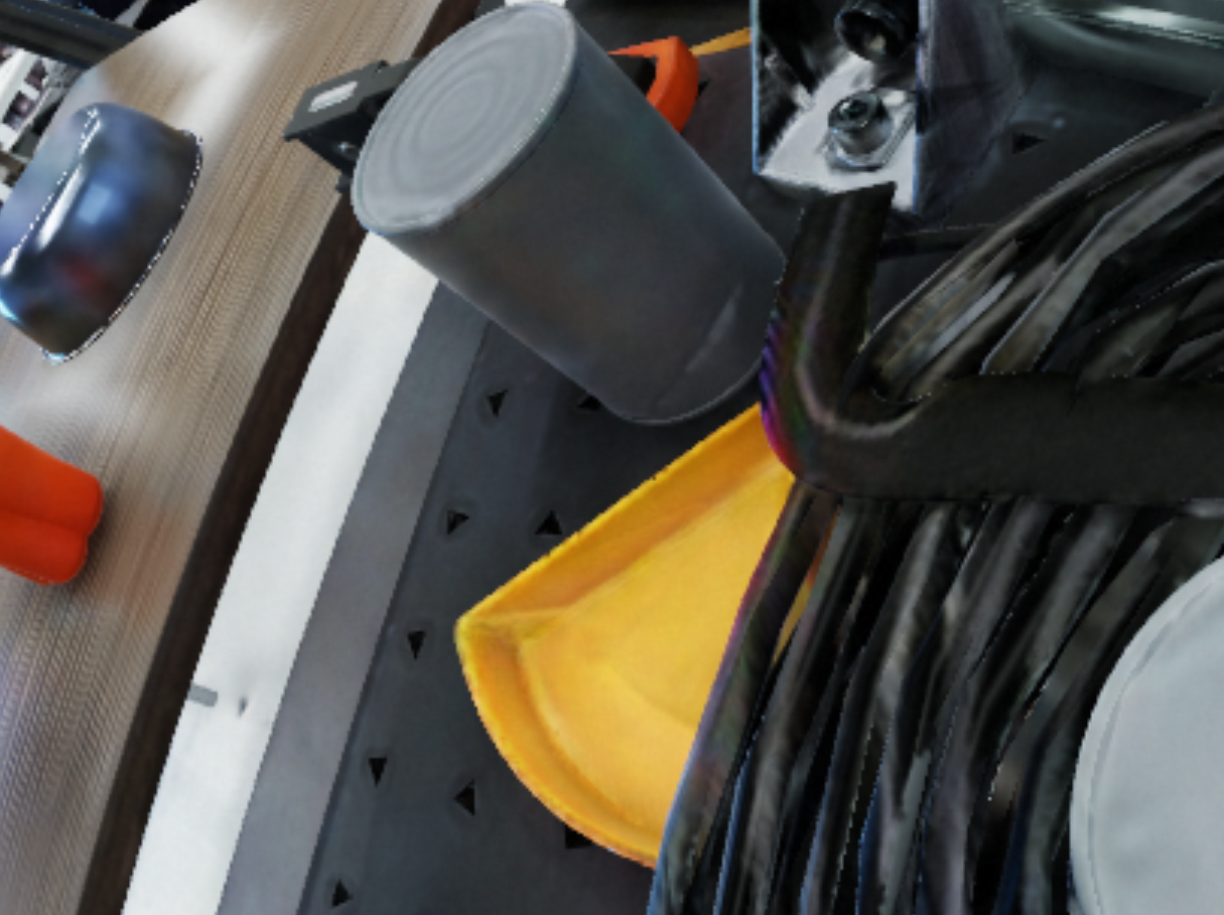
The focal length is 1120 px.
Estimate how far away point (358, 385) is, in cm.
155.2
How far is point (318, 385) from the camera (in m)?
1.614
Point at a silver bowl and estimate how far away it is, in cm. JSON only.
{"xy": [110, 182], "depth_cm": 37.3}
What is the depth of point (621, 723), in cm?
16.8
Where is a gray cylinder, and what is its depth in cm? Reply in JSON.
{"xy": [678, 309], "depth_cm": 16.8}
